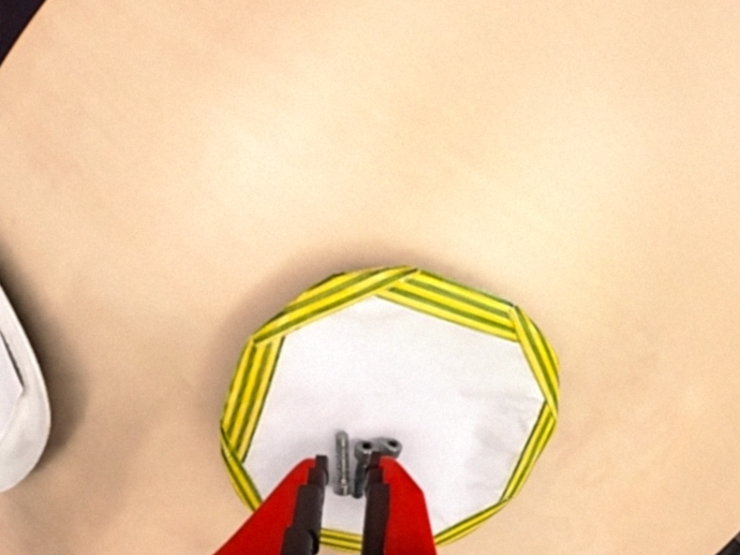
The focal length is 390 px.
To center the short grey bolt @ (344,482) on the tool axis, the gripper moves one centimetre left and three centimetres down.
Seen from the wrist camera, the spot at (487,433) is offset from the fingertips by six centimetres right.
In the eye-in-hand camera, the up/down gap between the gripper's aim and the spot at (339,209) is nine centimetres up.
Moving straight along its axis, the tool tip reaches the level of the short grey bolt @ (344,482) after one centimetre.
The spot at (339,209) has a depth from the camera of sixteen centimetres.
